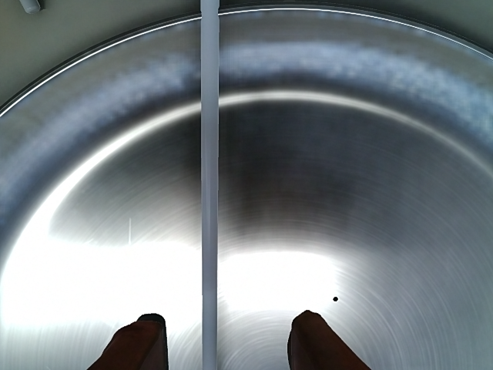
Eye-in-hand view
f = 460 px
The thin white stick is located 36 millimetres from the end effector's fingertips.
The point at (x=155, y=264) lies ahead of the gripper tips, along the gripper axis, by 45 millimetres.
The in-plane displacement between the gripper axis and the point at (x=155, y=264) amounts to 25 millimetres to the left and 0 millimetres up.
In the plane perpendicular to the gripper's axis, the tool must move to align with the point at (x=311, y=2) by 23 millimetres to the right and 83 millimetres up.
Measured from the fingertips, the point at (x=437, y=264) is 84 millimetres away.
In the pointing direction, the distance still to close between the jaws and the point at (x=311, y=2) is 32 millimetres.
